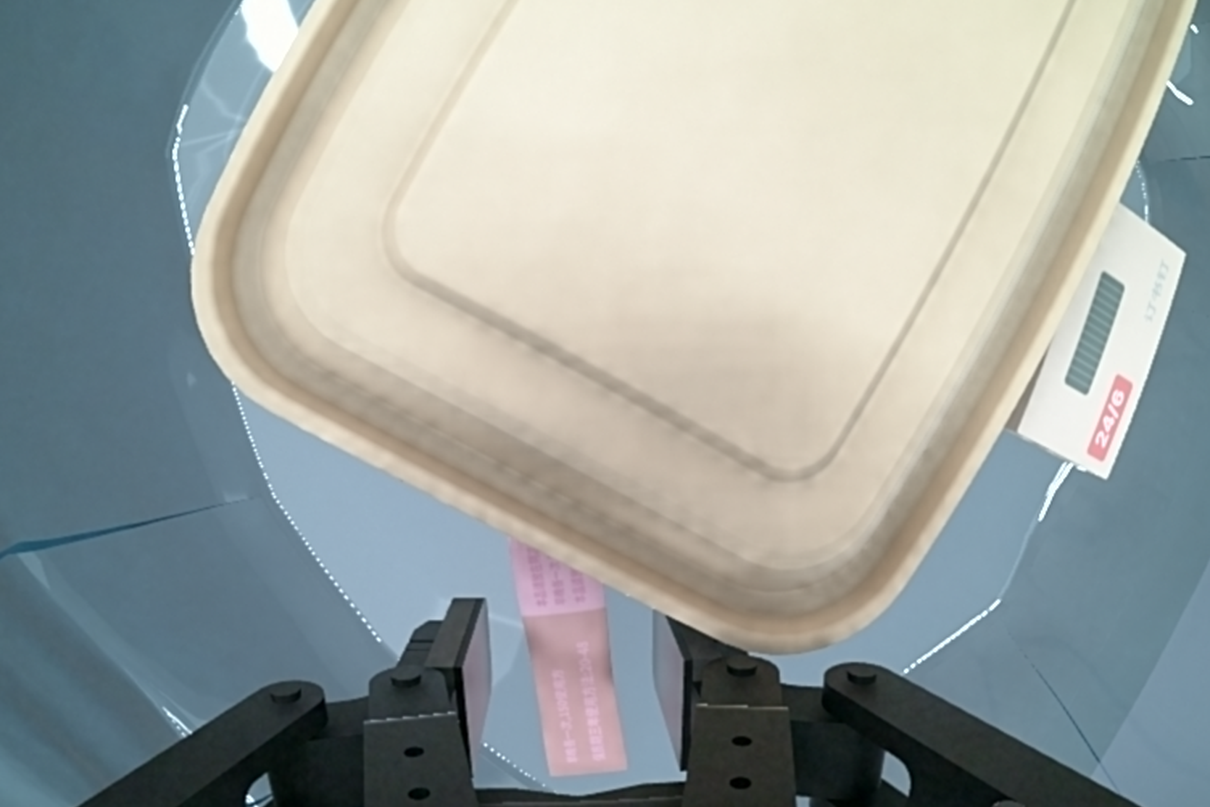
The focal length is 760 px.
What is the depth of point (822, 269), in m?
0.096
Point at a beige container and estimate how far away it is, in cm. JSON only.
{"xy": [664, 147], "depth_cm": 9.1}
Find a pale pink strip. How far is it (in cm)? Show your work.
Pixel: (571, 748)
Opposite edges: (530, 659), (608, 646)
Size in pixels = √((608 − 530)² + (659 − 646)²) = 79 px
Actual size ≈ 1.7 cm
Distance = focal length × actual size / size in pixels = 760 × 1.7 / 79 = 16.4 cm
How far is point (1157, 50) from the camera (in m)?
0.094
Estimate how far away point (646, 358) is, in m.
0.099
